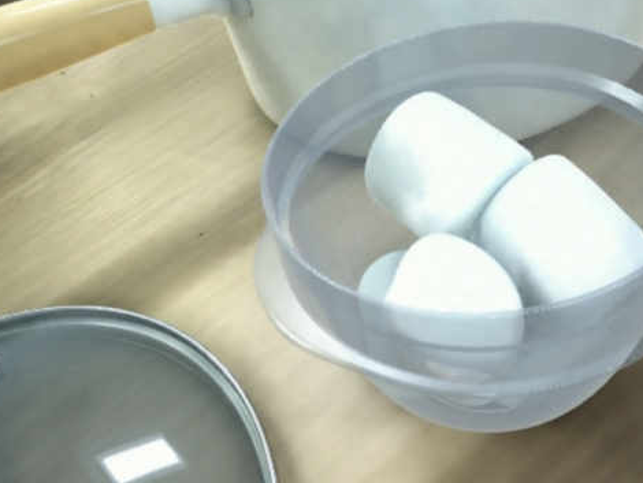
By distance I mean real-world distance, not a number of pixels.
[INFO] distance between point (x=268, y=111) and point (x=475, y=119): 0.129 m
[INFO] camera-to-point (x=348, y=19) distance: 0.214 m
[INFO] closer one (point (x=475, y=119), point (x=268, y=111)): point (x=475, y=119)
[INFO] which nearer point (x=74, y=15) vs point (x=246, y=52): point (x=74, y=15)
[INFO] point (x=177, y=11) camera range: 0.232 m
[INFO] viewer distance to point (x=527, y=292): 0.147 m
